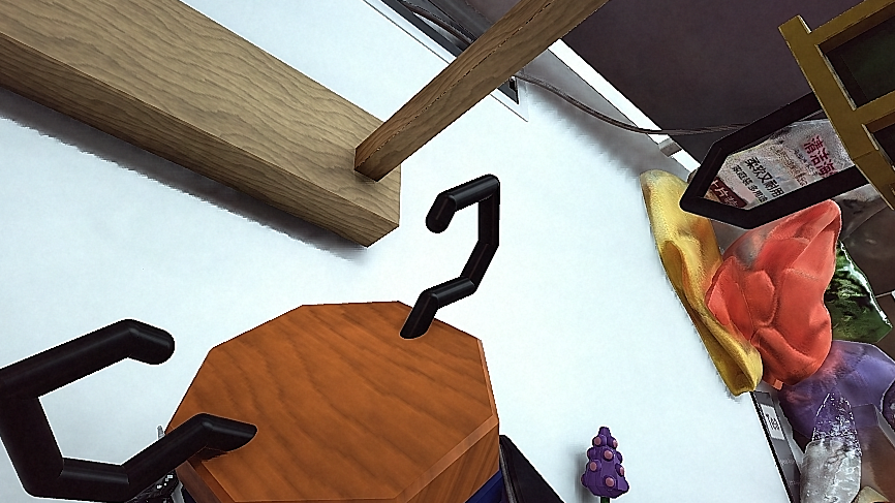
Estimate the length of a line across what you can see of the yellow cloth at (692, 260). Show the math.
True size: about 25.6 cm
Edges: (659, 170), (742, 393)
Size in pixels = sqrt((742 - 659)^2 + (393 - 170)^2) = 238 px
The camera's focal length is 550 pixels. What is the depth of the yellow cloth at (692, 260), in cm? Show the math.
Depth = focal length * true size / size in pixels = 550 * 25.6 / 238 = 59.2 cm
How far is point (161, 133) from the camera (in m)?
0.242
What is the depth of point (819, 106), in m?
0.123
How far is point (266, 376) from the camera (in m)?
0.095
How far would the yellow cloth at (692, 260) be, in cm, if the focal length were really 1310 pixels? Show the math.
Depth = focal length * true size / size in pixels = 1310 * 25.6 / 238 = 140.9 cm
